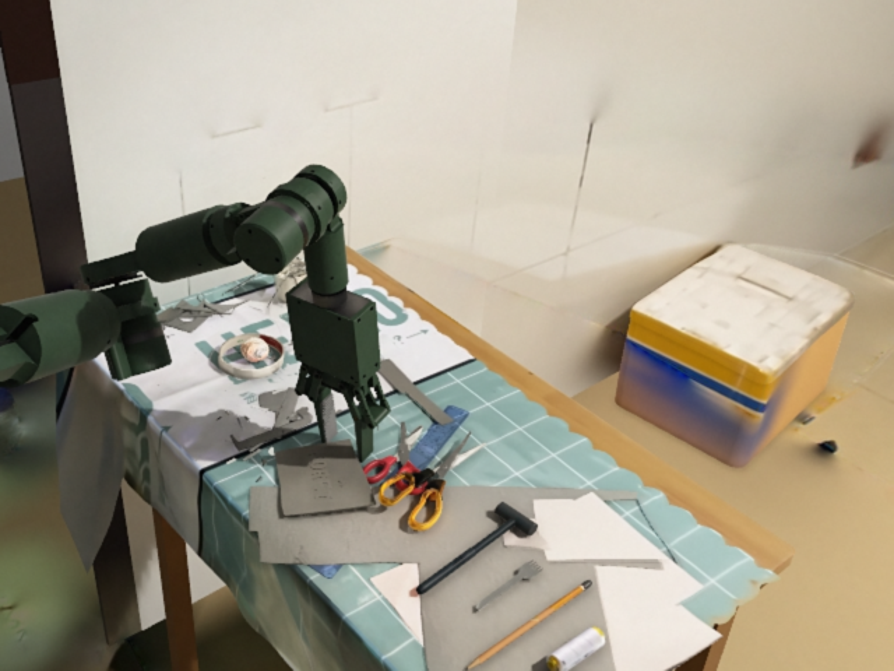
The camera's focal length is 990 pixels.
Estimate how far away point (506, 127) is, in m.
2.008
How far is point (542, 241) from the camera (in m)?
2.276
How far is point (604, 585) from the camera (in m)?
1.047
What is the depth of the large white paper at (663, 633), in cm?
102.6
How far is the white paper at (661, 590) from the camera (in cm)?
109.6
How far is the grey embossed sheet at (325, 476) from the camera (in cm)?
113.0
